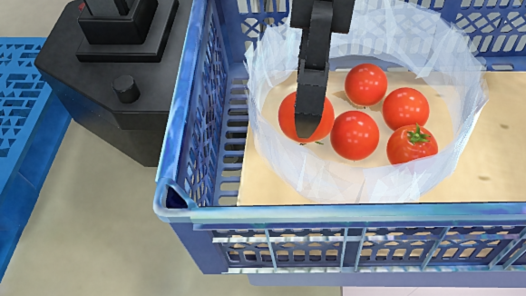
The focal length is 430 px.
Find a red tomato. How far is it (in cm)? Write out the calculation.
Pixel: (404, 112)
Edge pixels: (381, 112), (428, 104)
Span in pixels = sqrt((428 - 381)^2 + (112 - 104)^2) = 48 px
Physical span: about 5.8 cm
Depth = focal length * physical span / span in pixels = 430 * 5.8 / 48 = 52.0 cm
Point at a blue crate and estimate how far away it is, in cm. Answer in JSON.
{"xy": [171, 176], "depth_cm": 36.9}
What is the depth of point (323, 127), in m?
0.457
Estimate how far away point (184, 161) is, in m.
0.398
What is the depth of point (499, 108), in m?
0.583
